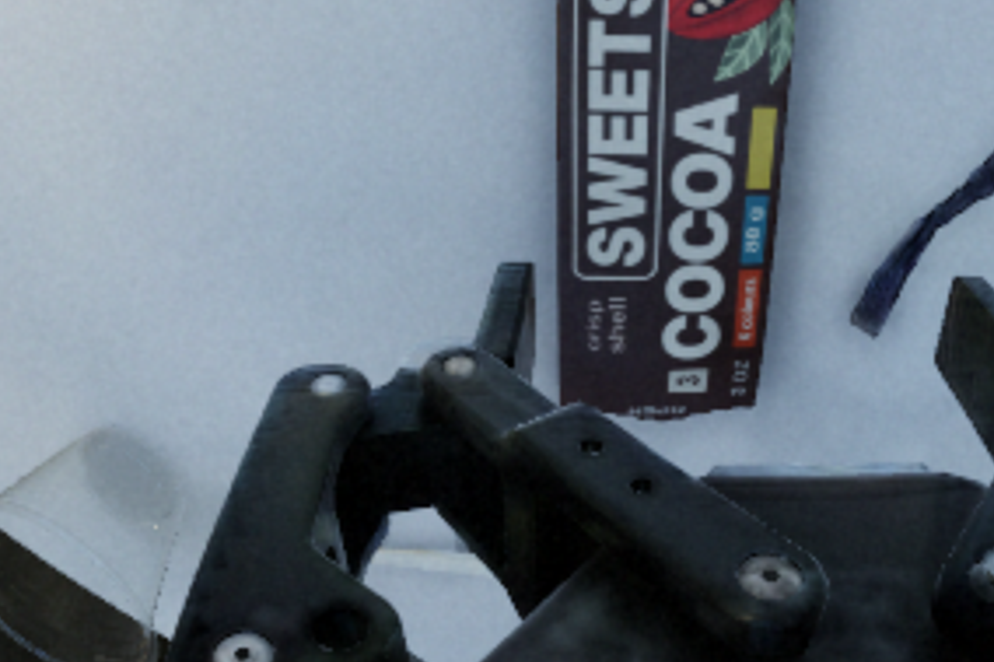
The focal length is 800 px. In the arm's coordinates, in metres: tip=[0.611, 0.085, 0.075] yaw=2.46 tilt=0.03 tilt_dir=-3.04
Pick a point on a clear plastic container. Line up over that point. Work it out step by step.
Clear plastic container: at (120, 499)
Spot straight below the gripper: (705, 194)
Gap right in the image ≈ -0.204 m
Gap up in the image ≈ -0.112 m
Image right, in the arm's axes = (cos(yaw), sin(yaw)) = (cos(2.46), sin(2.46)) = (-0.777, 0.630)
Image up, in the arm's axes = (-sin(yaw), cos(yaw)) = (-0.630, -0.777)
Move = gap right × image right + gap up × image up = -0.204 × (-0.777, 0.630) + (-0.112) × (-0.630, -0.777) = (0.229, -0.041) m
Goal = tip + move = (0.611, 0.085) + (0.229, -0.041) = (0.840, 0.044) m
Length of the move = √(0.229² + (-0.041)²) = 0.233 m
Lined up to begin with (within 0.02 m)? 0.233 ≥ 0.02, so no
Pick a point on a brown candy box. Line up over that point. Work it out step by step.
Brown candy box: at (652, 173)
Spot straight below the gripper: (705, 194)
Gap right in the image ≈ -0.016 m
Gap up in the image ≈ 0.005 m
Image right, in the arm's axes = (cos(yaw), sin(yaw)) = (cos(2.46), sin(2.46)) = (-0.777, 0.630)
Image up, in the arm's axes = (-sin(yaw), cos(yaw)) = (-0.630, -0.777)
Move = gap right × image right + gap up × image up = -0.016 × (-0.777, 0.630) + 0.005 × (-0.630, -0.777) = (0.009, -0.014) m
Goal = tip + move = (0.611, 0.085) + (0.009, -0.014) = (0.620, 0.071) m
Length of the move = √(0.009² + (-0.014)²) = 0.017 m
Lined up to begin with (within 0.02 m)? 0.017 < 0.02, so yes
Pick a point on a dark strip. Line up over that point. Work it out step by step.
Dark strip: at (883, 281)
Spot straight below the gripper: (705, 194)
Gap right in the image ≈ 0.065 m
Gap up in the image ≈ -0.034 m
Image right, in the arm's axes = (cos(yaw), sin(yaw)) = (cos(2.46), sin(2.46)) = (-0.777, 0.630)
Image up, in the arm's axes = (-sin(yaw), cos(yaw)) = (-0.630, -0.777)
Move = gap right × image right + gap up × image up = 0.065 × (-0.777, 0.630) + (-0.034) × (-0.630, -0.777) = (-0.029, 0.067) m
Goal = tip + move = (0.611, 0.085) + (-0.029, 0.067) = (0.582, 0.152) m
Length of the move = √((-0.029)² + 0.067²) = 0.073 m
Lined up to begin with (within 0.02 m)? 0.073 ≥ 0.02, so no
